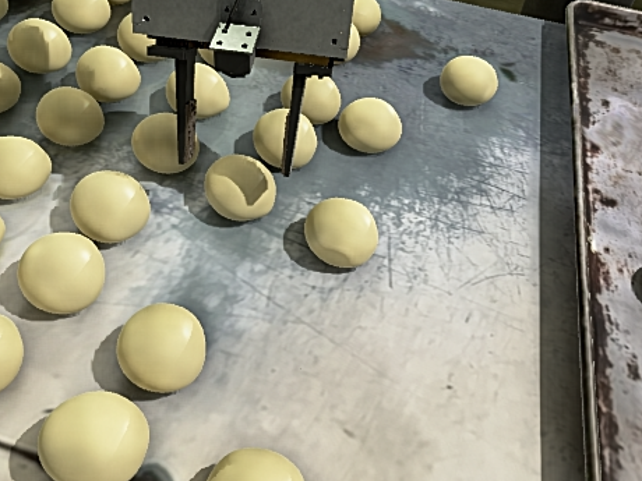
closest between the surface at (560, 56) and the dough ball at pixel (166, 361):
the dough ball at pixel (166, 361)
sensor-to-surface at (469, 431) distance:
0.397 meters
sensor-to-surface at (577, 430) distance:
0.404 meters
the surface at (201, 148) camera range:
0.542 meters
depth reading for the surface at (589, 141):
0.576 meters
farther target (the surface at (92, 434), the surface at (634, 170)):
the surface at (634, 170)
